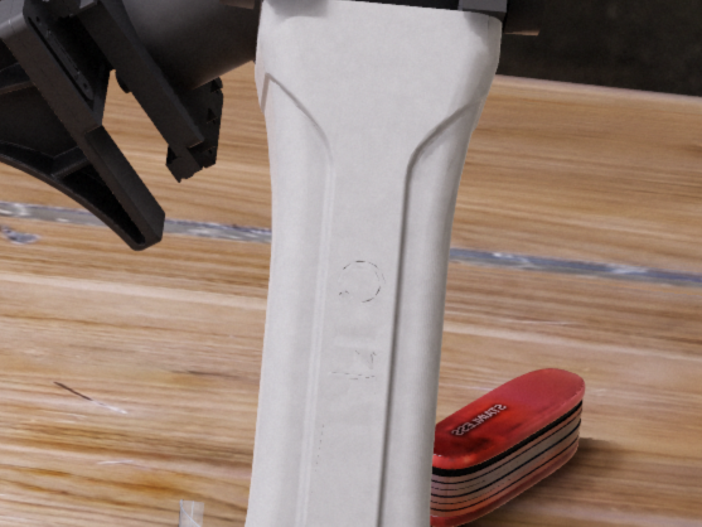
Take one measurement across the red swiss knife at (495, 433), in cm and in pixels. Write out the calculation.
Physical size ≈ 3.8 cm
Edges: (475, 399), (527, 487)
Size in pixels = √((527 - 475)² + (487 - 399)²) = 102 px
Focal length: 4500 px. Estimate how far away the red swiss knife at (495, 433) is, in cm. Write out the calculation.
Depth = focal length · physical size / size in pixels = 4500 · 3.8 / 102 = 167.6 cm
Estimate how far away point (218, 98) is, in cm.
160.8
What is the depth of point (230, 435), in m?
1.735
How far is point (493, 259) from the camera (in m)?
1.938
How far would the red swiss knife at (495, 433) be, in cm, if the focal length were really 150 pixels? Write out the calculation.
Depth = focal length · physical size / size in pixels = 150 · 3.8 / 102 = 5.6 cm
